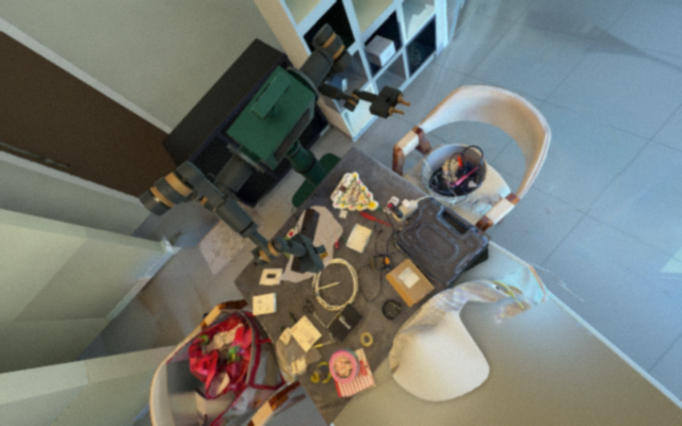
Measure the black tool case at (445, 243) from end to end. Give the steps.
Physical span ~ 26.5 cm
Endpoints: (413, 215), (469, 265)
Span in pixels = sqrt((469 - 413)**2 + (265 - 215)**2) = 75 px
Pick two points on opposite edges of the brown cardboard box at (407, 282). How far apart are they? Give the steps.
Physical span ~ 11.8 cm
Endpoints: (397, 292), (421, 272)
Span in pixels = sqrt((421 - 397)**2 + (292 - 272)**2) = 31 px
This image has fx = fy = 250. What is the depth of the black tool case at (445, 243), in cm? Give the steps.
Distance from the camera = focal length * physical span / span in pixels = 250 * 26.5 / 75 = 88.3 cm
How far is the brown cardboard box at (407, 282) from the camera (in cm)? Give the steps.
Distance from the camera = focal length * physical span / span in pixels = 250 * 11.8 / 31 = 95.2 cm
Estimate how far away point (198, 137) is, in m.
1.67
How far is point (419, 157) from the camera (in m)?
1.95
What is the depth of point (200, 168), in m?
1.73
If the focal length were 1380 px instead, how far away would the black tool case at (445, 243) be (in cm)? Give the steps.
Distance from the camera = focal length * physical span / span in pixels = 1380 * 26.5 / 75 = 487.6 cm
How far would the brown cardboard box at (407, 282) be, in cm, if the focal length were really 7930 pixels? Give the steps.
Distance from the camera = focal length * physical span / span in pixels = 7930 * 11.8 / 31 = 3018.5 cm
